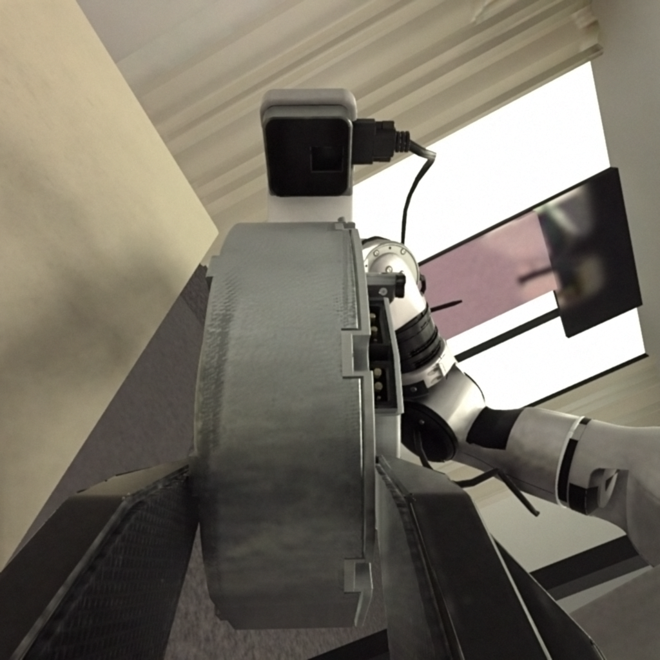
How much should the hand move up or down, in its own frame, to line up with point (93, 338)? 20 millimeters down
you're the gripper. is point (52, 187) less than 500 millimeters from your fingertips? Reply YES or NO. YES
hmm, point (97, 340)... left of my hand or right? left
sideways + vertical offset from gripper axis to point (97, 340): 121 millimeters left / 22 millimeters down
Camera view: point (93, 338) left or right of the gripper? left
